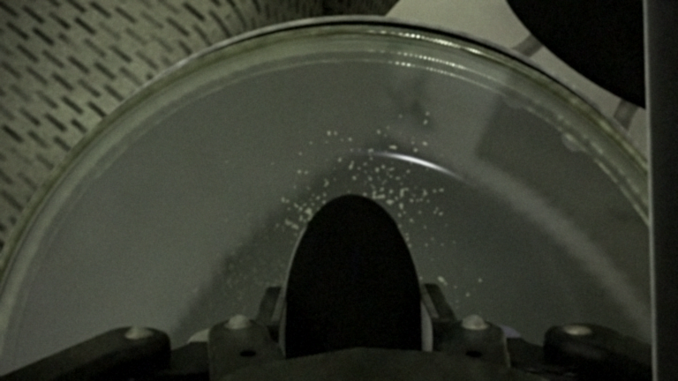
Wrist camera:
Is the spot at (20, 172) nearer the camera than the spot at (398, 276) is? No.
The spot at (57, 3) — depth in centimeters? 45 centimetres.
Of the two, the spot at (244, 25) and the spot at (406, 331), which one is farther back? The spot at (244, 25).
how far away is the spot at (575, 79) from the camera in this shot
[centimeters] 38 centimetres.
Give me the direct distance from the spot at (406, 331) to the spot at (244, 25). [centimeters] 33 centimetres.
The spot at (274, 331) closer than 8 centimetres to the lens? No.
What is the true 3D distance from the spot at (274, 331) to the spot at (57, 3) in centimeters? 36 centimetres.
